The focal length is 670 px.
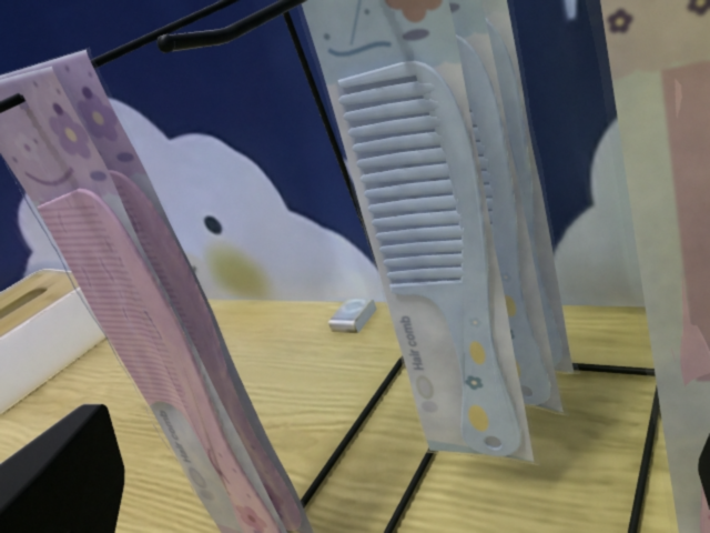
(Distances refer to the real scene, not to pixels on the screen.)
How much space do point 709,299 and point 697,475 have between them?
7.2cm

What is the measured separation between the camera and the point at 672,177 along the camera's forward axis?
18.1 cm

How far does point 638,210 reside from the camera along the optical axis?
18.9 centimetres

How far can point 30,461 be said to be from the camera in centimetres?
6.9

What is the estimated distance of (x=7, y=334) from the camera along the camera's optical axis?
0.615 meters

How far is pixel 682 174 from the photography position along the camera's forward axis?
17.9 cm

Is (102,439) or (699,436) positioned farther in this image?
(699,436)

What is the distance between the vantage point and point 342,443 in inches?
17.19

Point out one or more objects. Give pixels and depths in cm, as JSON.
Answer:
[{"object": "black wire rack", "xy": [264, 17], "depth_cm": 19.0}, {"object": "small silver block", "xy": [354, 309], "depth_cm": 57.4}, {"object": "blue comb", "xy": [453, 349], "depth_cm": 32.6}]

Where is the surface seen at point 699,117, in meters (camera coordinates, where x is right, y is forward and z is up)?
(0.088, 0.171, 0.038)

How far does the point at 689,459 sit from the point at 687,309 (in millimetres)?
61

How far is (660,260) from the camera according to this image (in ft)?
0.637

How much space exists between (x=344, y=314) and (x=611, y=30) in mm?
422

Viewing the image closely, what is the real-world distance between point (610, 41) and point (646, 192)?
0.141 ft

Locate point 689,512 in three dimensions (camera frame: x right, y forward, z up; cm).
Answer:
(12.0, 24.1, -8.8)

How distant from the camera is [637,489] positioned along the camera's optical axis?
0.340m

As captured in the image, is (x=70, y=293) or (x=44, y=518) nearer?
(x=44, y=518)

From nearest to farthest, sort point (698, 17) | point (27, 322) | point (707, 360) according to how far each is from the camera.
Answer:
point (698, 17) < point (707, 360) < point (27, 322)
